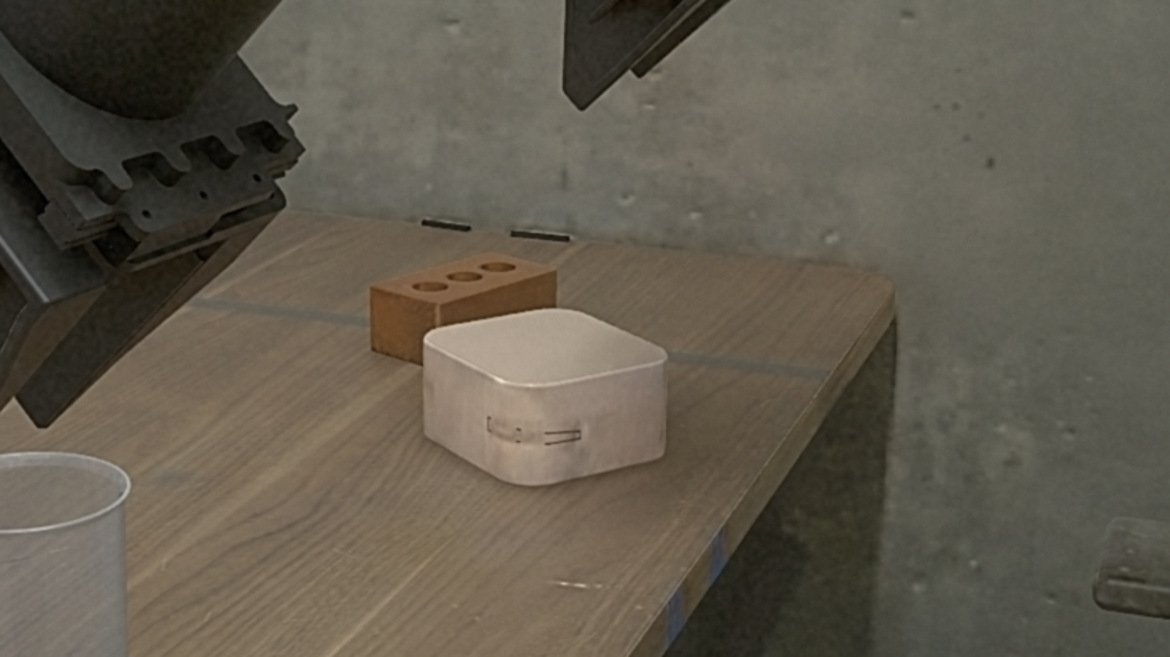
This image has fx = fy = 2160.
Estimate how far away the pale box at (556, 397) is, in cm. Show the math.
Actual span: about 12.3 cm
Edge pixels: (423, 397), (667, 397)
Span in pixels = 667 - 423 = 244 px
Distance = focal length * actual span / span in pixels = 2160 * 12.3 / 244 = 108.9 cm
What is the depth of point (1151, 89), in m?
1.311
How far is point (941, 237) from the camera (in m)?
1.378
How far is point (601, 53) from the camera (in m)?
0.850
